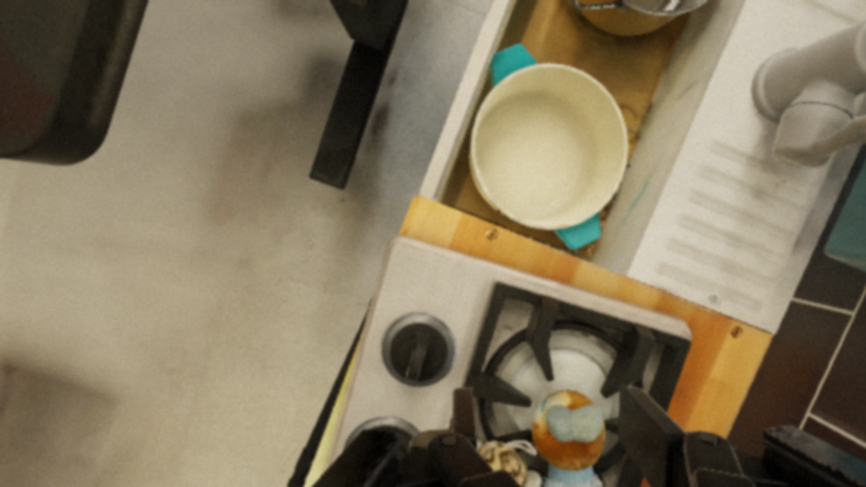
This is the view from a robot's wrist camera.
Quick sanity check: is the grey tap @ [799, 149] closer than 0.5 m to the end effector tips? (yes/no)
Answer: Yes
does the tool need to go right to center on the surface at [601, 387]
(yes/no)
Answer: Yes
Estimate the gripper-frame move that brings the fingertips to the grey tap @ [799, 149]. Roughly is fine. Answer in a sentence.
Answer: The gripper should go 0.16 m to the right, 0.11 m up and 0.09 m forward.
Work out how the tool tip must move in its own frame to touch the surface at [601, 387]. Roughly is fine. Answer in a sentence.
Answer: Move the gripper 0.07 m to the right, 0.05 m down and 0.13 m forward.
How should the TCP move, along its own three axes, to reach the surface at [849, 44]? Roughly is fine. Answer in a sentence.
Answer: It's 0.18 m to the right, 0.16 m up and 0.08 m forward in the gripper's frame.
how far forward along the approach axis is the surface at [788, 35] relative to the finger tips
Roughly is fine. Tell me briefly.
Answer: 0.15 m in the pointing direction.
